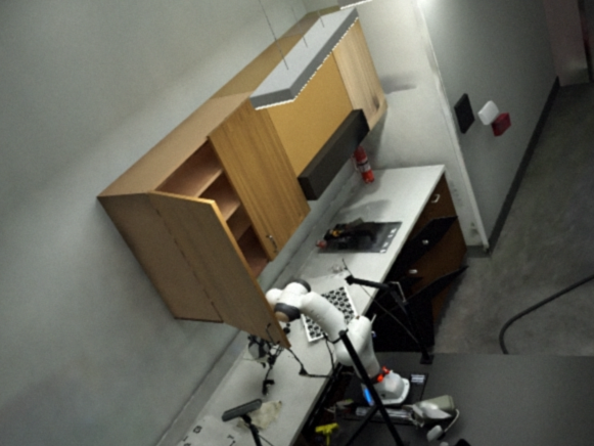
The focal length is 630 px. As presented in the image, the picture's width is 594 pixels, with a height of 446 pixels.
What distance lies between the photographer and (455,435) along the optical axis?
265.9 cm

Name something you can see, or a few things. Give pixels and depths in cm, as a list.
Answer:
- wooden cabinet door (221, 261): 257.3 cm
- white paper sheets (216, 441): 309.0 cm

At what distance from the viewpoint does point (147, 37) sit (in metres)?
3.110

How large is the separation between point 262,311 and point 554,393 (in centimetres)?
127.8

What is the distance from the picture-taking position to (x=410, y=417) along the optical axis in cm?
274.2

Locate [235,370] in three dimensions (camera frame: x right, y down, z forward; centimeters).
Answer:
(-33.8, 81.5, 347.8)

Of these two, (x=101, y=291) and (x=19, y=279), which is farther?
(x=101, y=291)

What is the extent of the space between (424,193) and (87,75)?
232.8 cm

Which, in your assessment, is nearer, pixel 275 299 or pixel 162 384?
pixel 275 299

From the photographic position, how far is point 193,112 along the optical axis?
334.6 centimetres

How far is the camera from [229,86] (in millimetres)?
3487

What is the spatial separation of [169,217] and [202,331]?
36.74 inches

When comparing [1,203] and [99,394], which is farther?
[99,394]

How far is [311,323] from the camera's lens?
3.524 metres

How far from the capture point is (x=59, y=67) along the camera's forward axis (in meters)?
2.711

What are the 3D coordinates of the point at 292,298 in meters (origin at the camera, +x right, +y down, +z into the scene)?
(-0.018, 0.328, 2.755)

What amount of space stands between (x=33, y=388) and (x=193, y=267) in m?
0.813

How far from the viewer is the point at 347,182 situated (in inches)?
180.04
